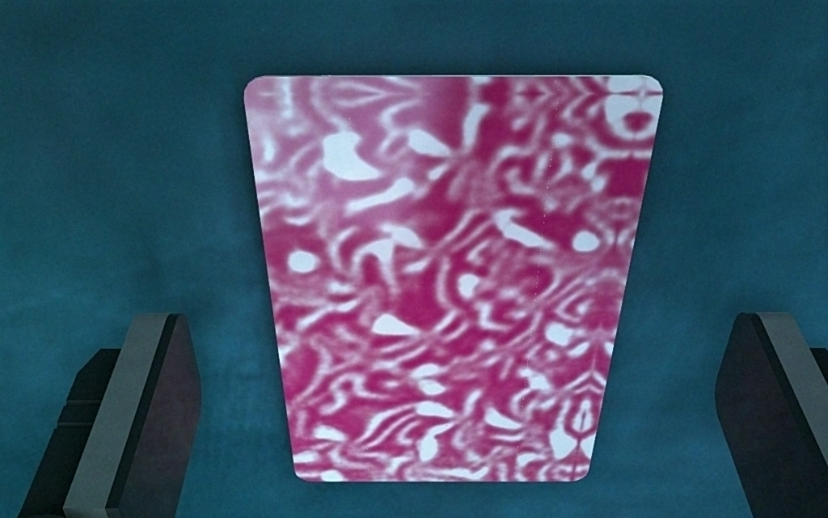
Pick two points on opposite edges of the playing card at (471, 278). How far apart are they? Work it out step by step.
Actual span ~ 5.7 cm
Edges: (268, 278), (626, 278)
Span in pixels = 626 - 268 = 358 px
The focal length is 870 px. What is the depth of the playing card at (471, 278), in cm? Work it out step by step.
Depth = focal length * actual span / span in pixels = 870 * 5.7 / 358 = 13.9 cm
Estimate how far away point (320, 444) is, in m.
0.164
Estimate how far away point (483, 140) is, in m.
0.123
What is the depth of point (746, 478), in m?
0.131
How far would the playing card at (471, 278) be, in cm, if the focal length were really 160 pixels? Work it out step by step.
Depth = focal length * actual span / span in pixels = 160 * 5.7 / 358 = 2.5 cm
